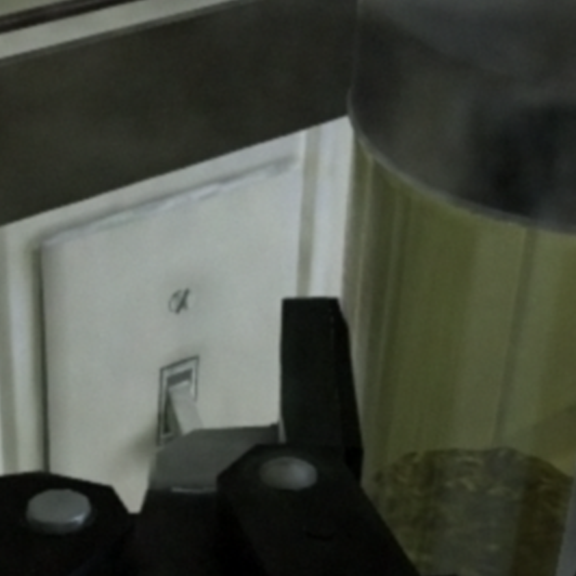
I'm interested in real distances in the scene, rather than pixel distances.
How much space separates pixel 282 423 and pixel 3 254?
0.19 meters

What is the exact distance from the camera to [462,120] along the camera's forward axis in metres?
0.13

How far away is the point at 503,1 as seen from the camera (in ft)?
0.46

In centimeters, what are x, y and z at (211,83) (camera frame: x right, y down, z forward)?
(-1.1, -2.9, 21.0)

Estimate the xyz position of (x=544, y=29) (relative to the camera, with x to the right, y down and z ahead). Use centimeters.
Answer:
(2.4, -2.4, 13.4)

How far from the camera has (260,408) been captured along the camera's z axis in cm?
39.1

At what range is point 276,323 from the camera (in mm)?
377

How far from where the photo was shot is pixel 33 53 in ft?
0.62

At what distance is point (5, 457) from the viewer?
1.157 ft

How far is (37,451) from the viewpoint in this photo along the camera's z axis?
35.5cm

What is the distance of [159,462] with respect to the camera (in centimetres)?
13.4

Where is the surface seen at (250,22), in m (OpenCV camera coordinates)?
(-0.005, -0.038, 0.208)

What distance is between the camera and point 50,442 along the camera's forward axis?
0.35 meters

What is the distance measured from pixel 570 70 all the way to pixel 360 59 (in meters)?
0.02
